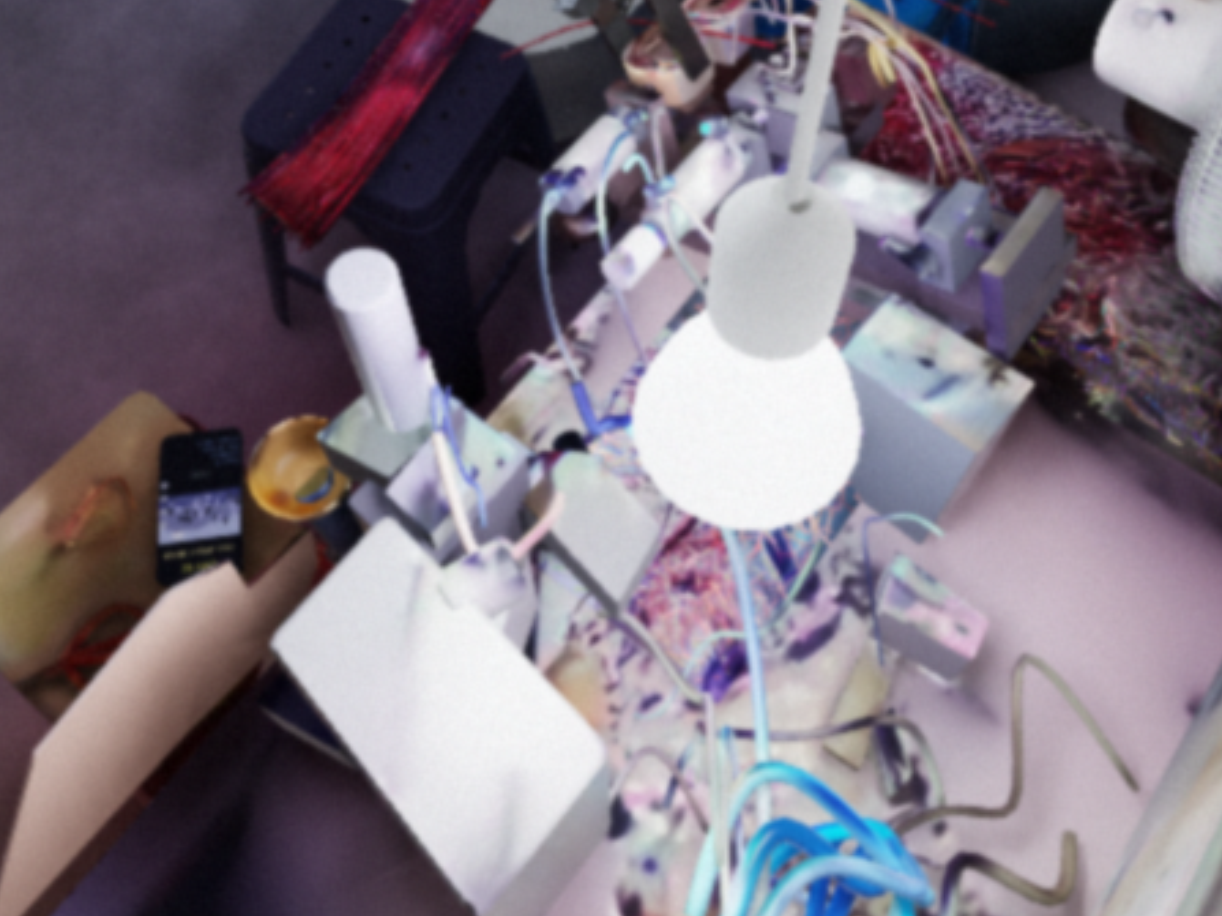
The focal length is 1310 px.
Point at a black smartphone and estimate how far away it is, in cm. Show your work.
Location: (198, 515)
Endpoints: (159, 507), (242, 507)
Size in pixels = 242 − 159 = 83 px
True size ≈ 8.3 cm
Depth = focal length × true size / size in pixels = 1310 × 8.3 / 83 = 131.0 cm
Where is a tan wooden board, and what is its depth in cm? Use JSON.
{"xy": [15, 578], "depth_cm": 127.9}
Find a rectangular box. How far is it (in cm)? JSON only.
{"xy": [408, 591], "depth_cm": 70.6}
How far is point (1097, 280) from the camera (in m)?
1.063
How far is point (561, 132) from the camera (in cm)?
201.7
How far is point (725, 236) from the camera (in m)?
0.365
